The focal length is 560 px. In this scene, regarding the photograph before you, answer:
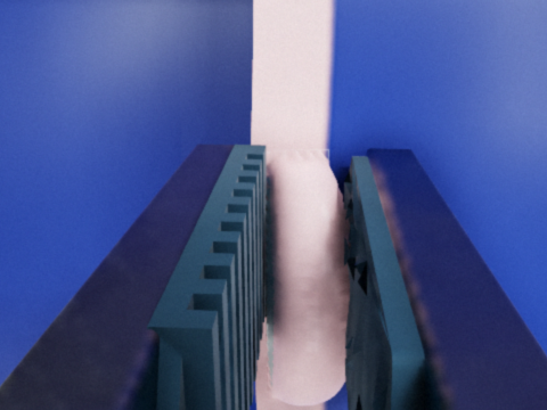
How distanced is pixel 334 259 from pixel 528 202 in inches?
1.23

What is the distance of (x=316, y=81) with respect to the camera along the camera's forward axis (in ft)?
0.236

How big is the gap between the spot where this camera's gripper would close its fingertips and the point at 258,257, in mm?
13

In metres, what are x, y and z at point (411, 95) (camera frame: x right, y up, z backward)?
(0.018, 0.014, -0.072)

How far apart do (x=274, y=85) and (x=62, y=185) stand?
0.167m

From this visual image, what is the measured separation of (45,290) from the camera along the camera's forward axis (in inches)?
8.64

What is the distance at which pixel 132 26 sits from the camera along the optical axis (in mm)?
218

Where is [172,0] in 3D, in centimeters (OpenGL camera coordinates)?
(-3.9, 8.0, -21.9)

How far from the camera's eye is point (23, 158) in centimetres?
21.5

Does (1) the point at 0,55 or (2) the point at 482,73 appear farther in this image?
(1) the point at 0,55

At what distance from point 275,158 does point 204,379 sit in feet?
0.136

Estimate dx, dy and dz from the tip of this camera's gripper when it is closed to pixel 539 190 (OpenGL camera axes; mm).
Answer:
(33, 6, 0)

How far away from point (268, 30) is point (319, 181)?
0.80 inches

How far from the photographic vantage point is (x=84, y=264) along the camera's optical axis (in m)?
0.222

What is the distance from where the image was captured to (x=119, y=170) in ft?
0.728

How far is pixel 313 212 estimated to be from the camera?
0.213 ft

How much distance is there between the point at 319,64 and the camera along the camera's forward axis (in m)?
0.071

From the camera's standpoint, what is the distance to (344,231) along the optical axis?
6.5 centimetres

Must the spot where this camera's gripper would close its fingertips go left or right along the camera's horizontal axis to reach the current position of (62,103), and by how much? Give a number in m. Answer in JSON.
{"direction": "left", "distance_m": 0.084}

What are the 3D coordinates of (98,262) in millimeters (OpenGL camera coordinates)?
(-69, -23, -223)

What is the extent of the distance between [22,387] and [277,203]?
0.043 meters

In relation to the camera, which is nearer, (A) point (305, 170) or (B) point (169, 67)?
(A) point (305, 170)

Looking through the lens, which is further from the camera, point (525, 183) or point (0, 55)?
point (0, 55)

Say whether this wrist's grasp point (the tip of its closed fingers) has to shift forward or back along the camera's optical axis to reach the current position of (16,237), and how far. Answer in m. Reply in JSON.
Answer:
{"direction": "forward", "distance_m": 0.141}
